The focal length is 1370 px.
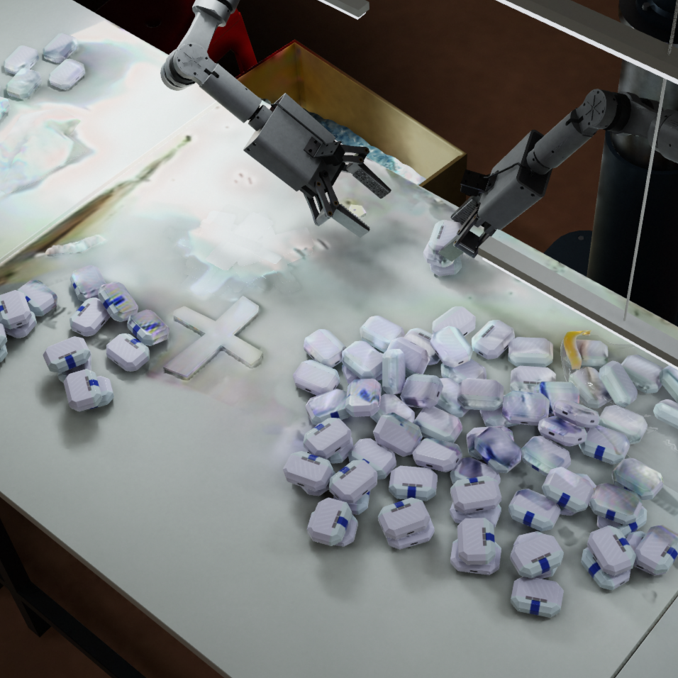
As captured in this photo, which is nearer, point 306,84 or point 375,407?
point 375,407

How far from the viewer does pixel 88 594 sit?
2.491 meters

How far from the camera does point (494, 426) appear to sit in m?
1.753

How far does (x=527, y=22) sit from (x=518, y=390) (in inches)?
72.98

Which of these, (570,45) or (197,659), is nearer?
(197,659)

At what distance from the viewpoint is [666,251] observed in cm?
206.3

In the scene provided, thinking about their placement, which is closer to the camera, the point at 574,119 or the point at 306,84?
the point at 574,119

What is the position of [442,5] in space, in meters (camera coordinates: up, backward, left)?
(0.844, -3.476, -0.263)

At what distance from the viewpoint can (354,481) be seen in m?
1.687

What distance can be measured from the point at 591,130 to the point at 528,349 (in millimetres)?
320

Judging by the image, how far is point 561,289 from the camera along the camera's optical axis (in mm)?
1238

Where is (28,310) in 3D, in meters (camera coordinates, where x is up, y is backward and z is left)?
(0.040, -1.894, 0.428)

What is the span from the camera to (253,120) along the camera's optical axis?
1860 millimetres

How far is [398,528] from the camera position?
1.642 meters

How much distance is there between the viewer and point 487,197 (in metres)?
1.781

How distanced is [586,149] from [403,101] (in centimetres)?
45.3

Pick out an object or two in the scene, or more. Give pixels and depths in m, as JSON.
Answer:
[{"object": "white case", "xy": [359, 359], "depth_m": 1.804}]

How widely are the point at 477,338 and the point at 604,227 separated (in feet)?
1.194
